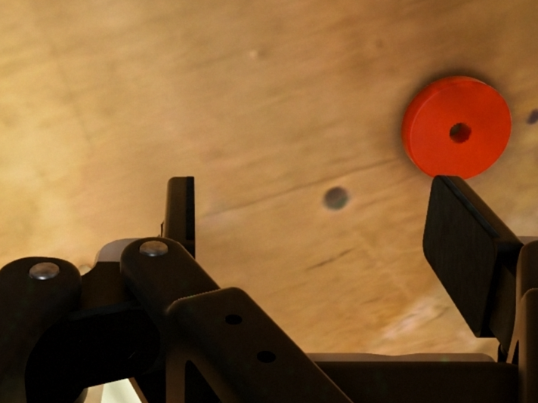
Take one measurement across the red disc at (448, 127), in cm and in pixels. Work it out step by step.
Actual size ≈ 3.8 cm
Opposite edges: (401, 127), (511, 127)
Apparent size = 511 - 401 = 110 px
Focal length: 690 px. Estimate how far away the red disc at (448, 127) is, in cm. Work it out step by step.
Distance = focal length * actual size / apparent size = 690 * 3.8 / 110 = 23.8 cm
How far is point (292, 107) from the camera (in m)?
0.247
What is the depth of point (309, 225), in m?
0.265
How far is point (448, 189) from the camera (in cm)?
15.5
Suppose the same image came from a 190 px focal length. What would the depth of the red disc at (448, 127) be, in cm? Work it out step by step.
Distance = focal length * actual size / apparent size = 190 * 3.8 / 110 = 6.6 cm
